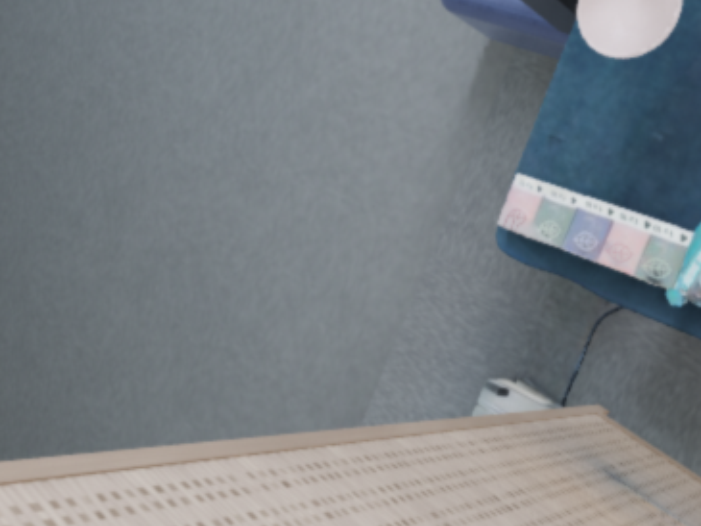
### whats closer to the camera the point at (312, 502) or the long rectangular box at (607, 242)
point at (312, 502)

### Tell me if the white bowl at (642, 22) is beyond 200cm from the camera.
No

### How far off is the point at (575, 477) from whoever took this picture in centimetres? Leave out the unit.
145

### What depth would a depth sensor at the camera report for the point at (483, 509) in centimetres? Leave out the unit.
116

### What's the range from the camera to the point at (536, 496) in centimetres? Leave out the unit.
129

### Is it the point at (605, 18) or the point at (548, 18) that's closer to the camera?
point at (605, 18)

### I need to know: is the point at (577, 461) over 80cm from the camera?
Yes

